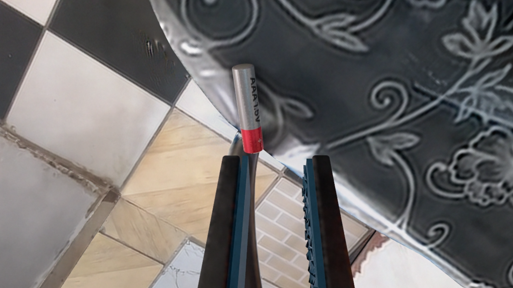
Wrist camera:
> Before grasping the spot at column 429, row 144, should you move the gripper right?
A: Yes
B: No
A
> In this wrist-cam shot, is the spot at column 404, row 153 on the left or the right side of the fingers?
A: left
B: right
B
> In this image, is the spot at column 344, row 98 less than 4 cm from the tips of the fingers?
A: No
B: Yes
A
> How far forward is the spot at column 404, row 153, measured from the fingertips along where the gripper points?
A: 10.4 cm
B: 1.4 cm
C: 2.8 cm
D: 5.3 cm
D
